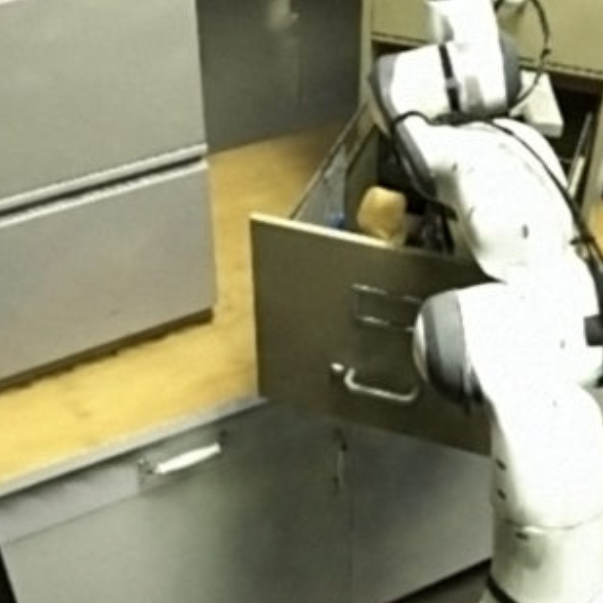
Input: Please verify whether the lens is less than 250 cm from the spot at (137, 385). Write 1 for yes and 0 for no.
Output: 1
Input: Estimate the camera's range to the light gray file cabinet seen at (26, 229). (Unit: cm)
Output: 146
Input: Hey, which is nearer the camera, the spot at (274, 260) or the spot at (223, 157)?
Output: spot at (274, 260)
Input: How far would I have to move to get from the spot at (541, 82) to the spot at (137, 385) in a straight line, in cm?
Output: 75
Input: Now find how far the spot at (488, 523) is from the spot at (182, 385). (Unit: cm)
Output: 90
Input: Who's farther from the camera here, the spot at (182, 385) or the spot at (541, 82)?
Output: spot at (182, 385)
